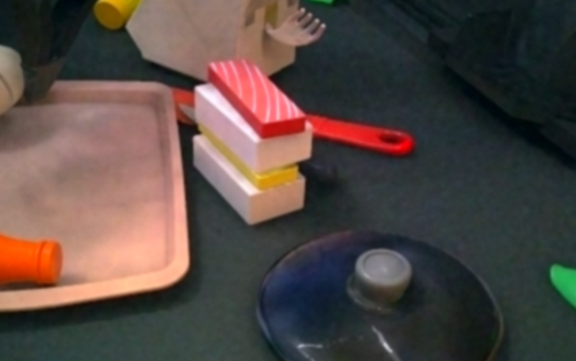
Please verify whether the lens is less than 15 centimetres from the black pot lid at column 436, row 333. -> No.
Compute the depth of the toy food slice at column 285, row 173 in camera coordinates. Roughly is fine. Don't use digits. -> Forty-two centimetres.
Depth reading at the striped toy food block at column 249, row 93? Roughly is fine. Don't use digits. -> Forty-two centimetres.
distance the toy food slice at column 285, row 173 and the black pot lid at column 436, row 333
Roughly is fine. Don't use digits. -> Thirteen centimetres.
Tell me how far it is between the striped toy food block at column 249, row 93 and point column 499, row 15. Roughly is fine. Don't use digits. -> Thirty centimetres.
Depth order question: does point column 304, row 82 come after point column 204, row 279 going away from the camera? -> Yes.
